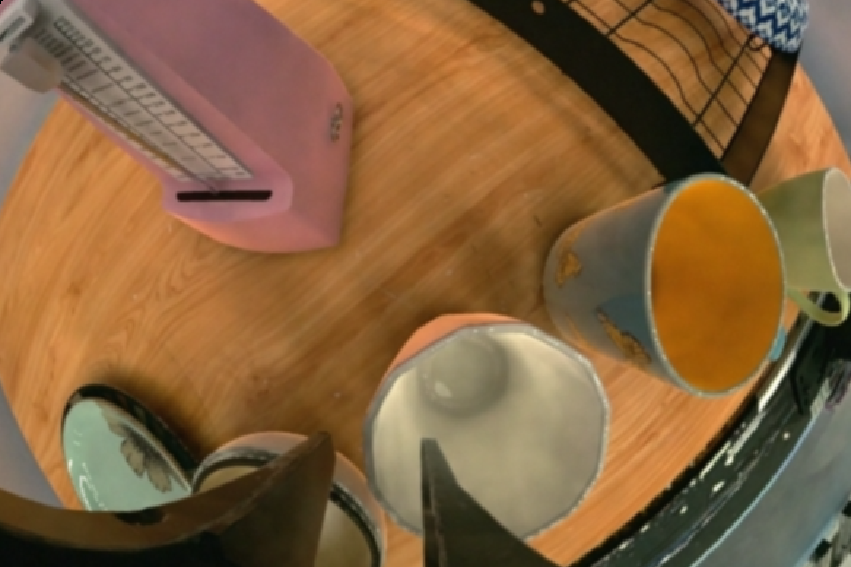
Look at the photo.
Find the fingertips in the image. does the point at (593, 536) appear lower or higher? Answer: lower
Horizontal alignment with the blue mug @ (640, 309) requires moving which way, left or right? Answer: right
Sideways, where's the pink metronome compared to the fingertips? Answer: left by 5.2 centimetres
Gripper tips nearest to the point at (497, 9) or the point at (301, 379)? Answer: the point at (301, 379)
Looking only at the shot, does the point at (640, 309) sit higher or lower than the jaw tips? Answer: higher
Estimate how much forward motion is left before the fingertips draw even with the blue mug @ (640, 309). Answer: 1.8 centimetres
